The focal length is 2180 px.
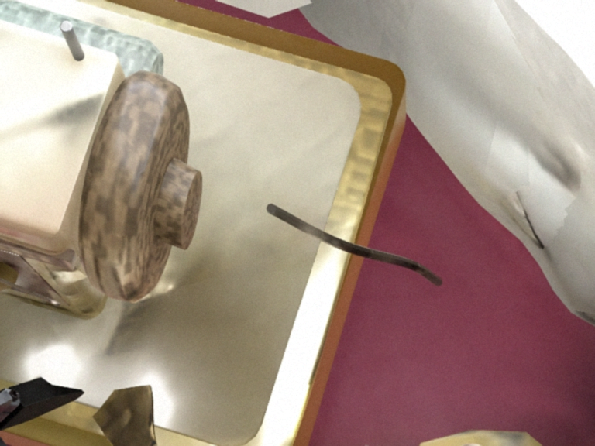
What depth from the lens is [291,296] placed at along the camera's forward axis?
1.13 m

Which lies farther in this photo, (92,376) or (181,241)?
(92,376)

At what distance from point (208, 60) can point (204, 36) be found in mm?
14

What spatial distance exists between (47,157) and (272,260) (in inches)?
8.68

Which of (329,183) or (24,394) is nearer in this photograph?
(24,394)

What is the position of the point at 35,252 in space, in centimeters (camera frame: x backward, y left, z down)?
(-96.1, 11.5, 1.3)

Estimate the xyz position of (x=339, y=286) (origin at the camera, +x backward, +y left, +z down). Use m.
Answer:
(-1.129, -0.022, 0.033)

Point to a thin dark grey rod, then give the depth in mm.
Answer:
(284, 217), 1079 mm

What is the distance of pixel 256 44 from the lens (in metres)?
1.16

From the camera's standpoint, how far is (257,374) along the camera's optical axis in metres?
1.12

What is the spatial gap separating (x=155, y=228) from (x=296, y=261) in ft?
0.57

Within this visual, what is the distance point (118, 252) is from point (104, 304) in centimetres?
18.9

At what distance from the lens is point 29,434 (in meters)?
1.12

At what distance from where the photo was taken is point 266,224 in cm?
113.6

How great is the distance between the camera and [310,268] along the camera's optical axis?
3.707ft

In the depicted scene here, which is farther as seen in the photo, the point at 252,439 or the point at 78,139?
the point at 252,439

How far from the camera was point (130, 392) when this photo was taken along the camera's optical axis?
1110mm

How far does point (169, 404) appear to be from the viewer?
1.12m
